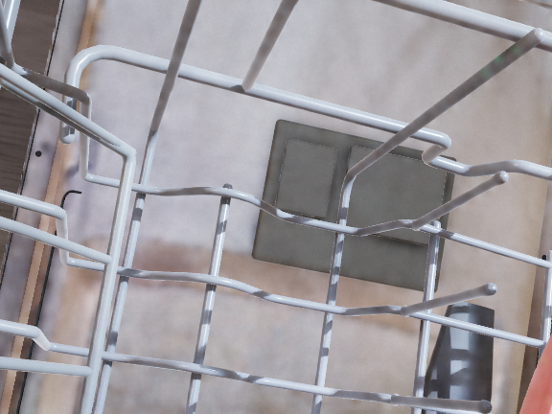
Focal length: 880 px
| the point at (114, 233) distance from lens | 0.23 m |
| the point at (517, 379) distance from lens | 0.69 m |
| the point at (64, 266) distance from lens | 0.63 m |
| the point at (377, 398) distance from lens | 0.30 m |
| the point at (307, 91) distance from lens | 0.68 m |
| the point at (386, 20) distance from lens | 0.70 m |
